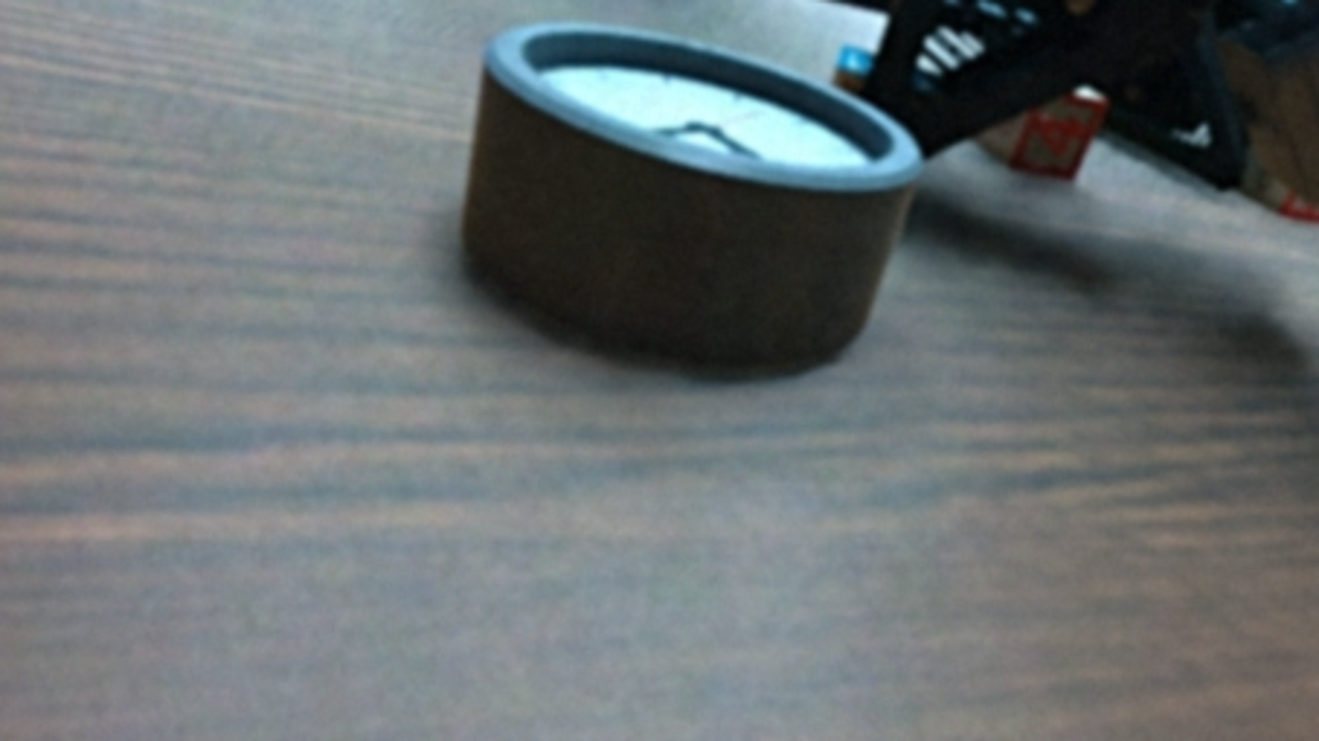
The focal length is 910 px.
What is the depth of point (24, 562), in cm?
7.9
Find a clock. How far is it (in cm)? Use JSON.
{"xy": [652, 254], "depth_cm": 12.8}
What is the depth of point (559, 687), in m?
0.08
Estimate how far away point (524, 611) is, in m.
0.09
